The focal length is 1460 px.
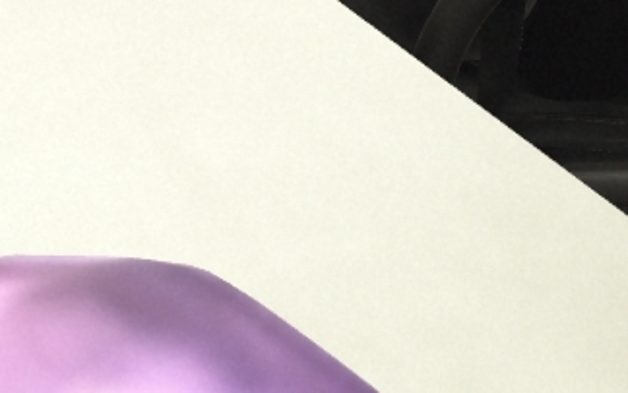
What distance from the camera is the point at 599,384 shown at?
220 millimetres

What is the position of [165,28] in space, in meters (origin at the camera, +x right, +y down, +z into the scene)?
(-0.030, -0.034, 0.293)

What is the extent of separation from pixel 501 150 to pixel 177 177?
60 millimetres

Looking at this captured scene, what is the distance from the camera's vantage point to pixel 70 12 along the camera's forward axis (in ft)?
0.97

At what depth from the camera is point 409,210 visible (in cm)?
25.1

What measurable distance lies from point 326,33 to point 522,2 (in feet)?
1.67

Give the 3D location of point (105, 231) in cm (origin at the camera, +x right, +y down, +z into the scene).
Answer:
(-3.4, 0.6, 23.7)

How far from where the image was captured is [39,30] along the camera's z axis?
0.944 feet

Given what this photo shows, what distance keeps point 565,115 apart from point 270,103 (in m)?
0.60

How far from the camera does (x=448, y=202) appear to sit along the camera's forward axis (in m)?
0.25

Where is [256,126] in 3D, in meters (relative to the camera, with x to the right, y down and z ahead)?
(-0.010, -0.013, 0.267)

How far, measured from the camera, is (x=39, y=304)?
118 mm

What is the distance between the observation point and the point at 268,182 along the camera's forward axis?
25.3 centimetres

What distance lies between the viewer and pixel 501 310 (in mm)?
232

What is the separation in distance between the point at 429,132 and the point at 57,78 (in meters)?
0.07

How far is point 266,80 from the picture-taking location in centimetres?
28.1
